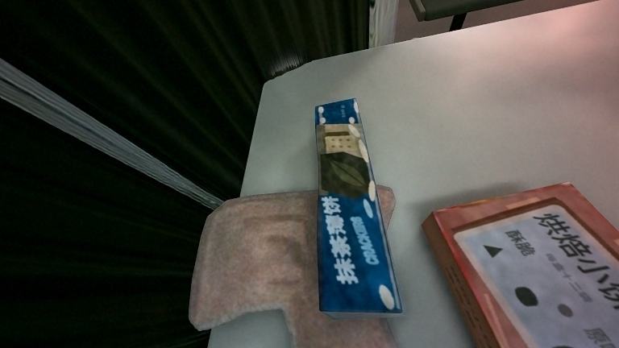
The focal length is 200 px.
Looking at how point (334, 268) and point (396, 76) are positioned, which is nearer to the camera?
point (334, 268)

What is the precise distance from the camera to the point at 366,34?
353 mm

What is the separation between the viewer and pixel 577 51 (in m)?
0.240

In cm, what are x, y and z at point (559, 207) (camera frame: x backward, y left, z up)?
(-13.7, -17.0, -2.3)

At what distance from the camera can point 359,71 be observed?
1.025 feet

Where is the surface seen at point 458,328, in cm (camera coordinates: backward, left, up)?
(-14.7, -10.9, -11.3)

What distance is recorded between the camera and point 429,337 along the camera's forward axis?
14.8 centimetres

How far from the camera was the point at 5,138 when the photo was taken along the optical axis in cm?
21.5

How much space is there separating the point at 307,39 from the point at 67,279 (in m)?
0.436

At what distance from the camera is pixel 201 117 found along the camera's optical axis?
363 millimetres

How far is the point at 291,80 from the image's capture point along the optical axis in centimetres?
34.1

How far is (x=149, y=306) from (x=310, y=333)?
0.917 feet

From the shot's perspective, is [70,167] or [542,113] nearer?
[542,113]

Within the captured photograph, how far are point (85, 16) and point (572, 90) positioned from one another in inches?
21.27

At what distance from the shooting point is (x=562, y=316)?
0.369 ft

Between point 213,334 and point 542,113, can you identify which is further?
point 542,113

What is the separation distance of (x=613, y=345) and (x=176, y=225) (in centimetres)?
51.2
